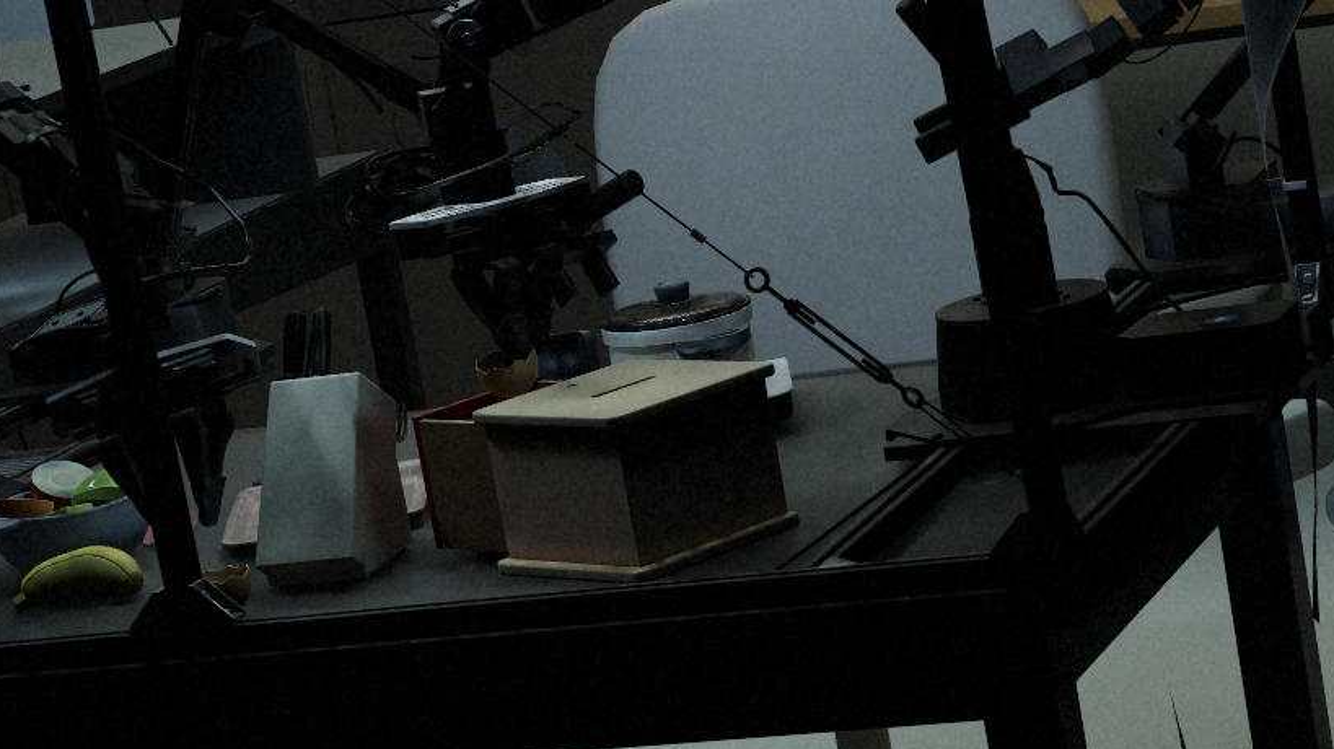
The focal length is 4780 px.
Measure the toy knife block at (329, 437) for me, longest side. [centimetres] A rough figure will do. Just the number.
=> 15
